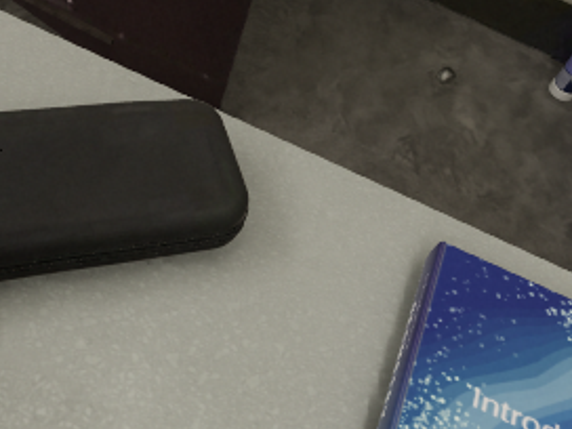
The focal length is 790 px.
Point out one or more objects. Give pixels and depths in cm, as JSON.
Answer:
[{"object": "black zippered case", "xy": [66, 196], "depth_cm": 43.9}]

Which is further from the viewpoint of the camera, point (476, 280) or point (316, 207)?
point (316, 207)

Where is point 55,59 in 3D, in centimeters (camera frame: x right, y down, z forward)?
(-16.6, -11.1, 55.7)

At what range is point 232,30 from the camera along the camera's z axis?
138.4cm

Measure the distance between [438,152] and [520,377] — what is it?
1.24 meters

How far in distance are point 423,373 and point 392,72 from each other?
140.6cm

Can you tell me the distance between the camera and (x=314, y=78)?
1.71m

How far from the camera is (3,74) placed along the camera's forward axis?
53.6 centimetres

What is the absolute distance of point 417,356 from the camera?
456 millimetres

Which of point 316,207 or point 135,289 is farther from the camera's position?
point 316,207

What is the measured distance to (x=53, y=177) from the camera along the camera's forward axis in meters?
0.44

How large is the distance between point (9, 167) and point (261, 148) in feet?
0.60

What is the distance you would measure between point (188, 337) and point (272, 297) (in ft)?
0.20

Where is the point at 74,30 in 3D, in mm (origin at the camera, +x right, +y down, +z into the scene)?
(-420, -365, 1533)

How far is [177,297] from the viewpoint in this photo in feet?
1.55

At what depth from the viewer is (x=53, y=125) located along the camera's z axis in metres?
0.47

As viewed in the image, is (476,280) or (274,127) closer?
(476,280)

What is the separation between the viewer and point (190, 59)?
4.830 ft
